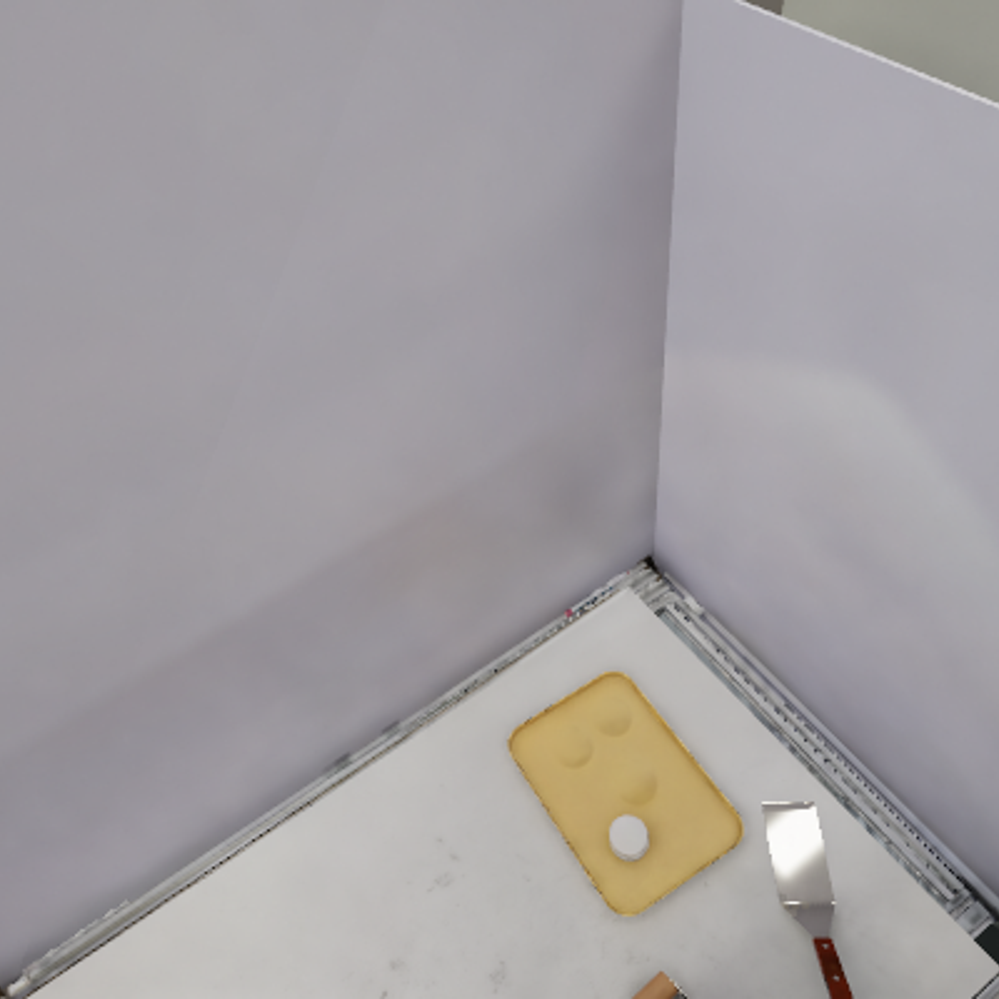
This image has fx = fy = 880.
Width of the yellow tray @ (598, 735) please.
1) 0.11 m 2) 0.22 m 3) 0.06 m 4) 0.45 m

2

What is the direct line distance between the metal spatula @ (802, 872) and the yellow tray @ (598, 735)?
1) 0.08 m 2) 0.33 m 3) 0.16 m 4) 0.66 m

2

